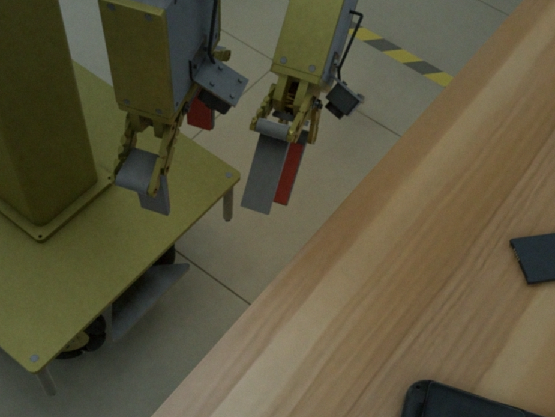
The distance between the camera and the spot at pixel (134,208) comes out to 1.3 m.
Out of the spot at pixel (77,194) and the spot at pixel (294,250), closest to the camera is the spot at pixel (77,194).
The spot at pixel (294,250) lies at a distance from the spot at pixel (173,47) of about 1.2 m.
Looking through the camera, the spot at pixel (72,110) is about 1.1 m away.
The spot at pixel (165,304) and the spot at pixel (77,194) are 0.3 m apart.
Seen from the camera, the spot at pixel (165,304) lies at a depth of 1.5 m.
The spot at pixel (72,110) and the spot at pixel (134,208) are 0.2 m apart.
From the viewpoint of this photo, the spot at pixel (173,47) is 0.4 m away.
